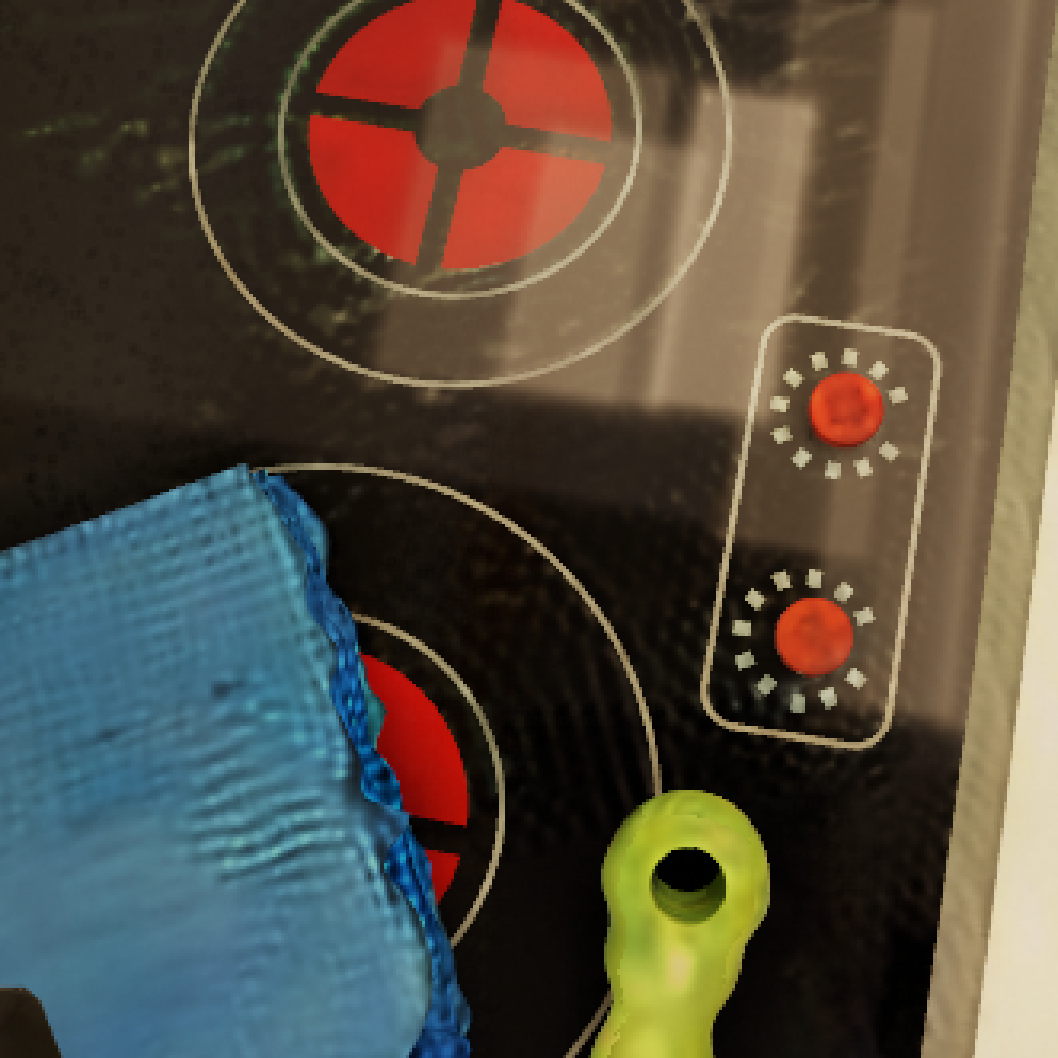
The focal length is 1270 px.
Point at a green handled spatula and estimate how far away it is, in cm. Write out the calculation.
Position in the image: (672, 998)
Edges: (607, 935), (744, 945)
Apparent span = sqrt((744 - 607)^2 + (945 - 935)^2) = 137 px
True span: about 1.8 cm
Depth = focal length * true span / apparent span = 1270 * 1.8 / 137 = 16.7 cm
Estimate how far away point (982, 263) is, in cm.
21.2
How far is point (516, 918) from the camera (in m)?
0.190
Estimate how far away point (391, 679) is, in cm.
19.7
